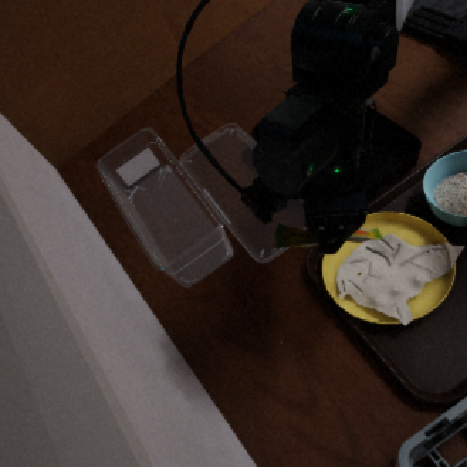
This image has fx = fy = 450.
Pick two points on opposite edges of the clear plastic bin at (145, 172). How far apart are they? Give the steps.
Actual span: about 13.4 cm
Opposite edges: (132, 232), (197, 185)
Apparent span = sqrt((197 - 132)^2 + (232 - 185)^2) = 80 px
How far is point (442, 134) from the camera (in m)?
0.770
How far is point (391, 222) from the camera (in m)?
0.708
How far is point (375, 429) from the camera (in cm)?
58.6
